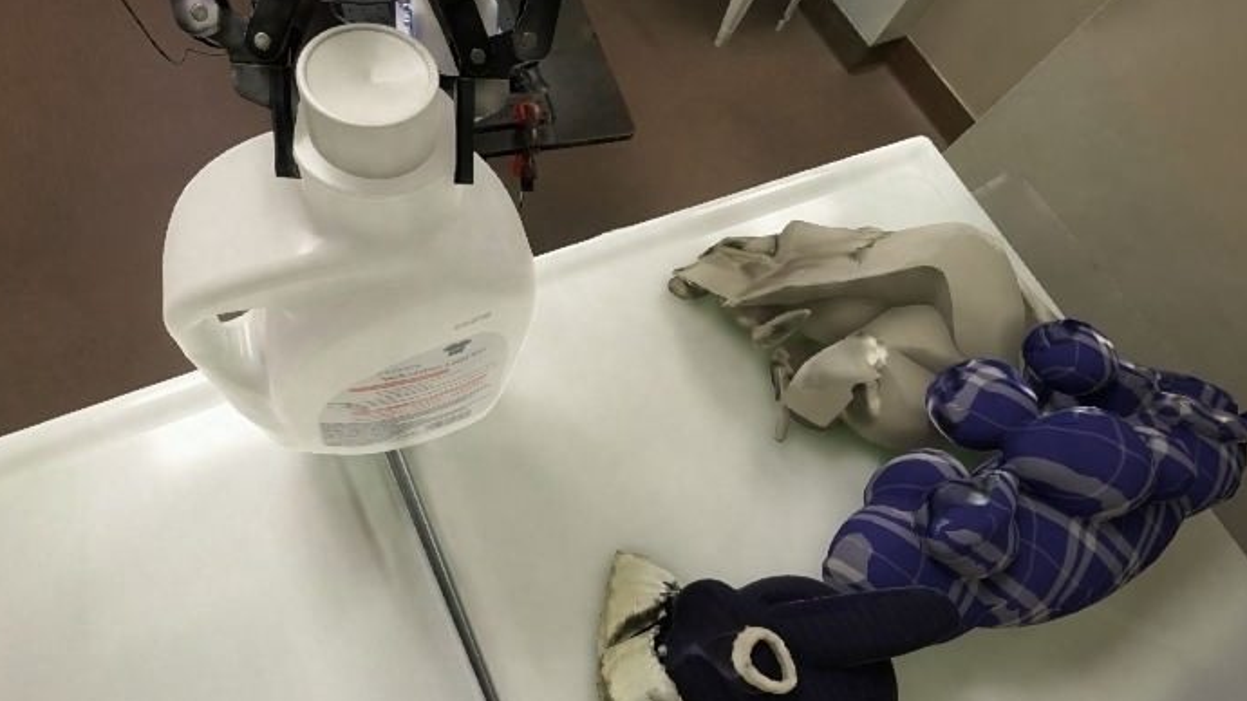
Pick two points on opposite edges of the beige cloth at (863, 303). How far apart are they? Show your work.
True size ≈ 18.1 cm
Edges: (862, 436), (864, 227)
Size in pixels = √((864 − 862)² + (436 − 227)²) = 209 px
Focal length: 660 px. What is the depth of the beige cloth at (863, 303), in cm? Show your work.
Distance = focal length × true size ÷ size in pixels = 660 × 18.1 ÷ 209 = 57.2 cm
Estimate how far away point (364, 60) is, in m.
0.222
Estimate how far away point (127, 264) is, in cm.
169.9
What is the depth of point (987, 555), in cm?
43.1
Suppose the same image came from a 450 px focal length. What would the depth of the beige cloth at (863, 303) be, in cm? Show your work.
Distance = focal length × true size ÷ size in pixels = 450 × 18.1 ÷ 209 = 39.0 cm
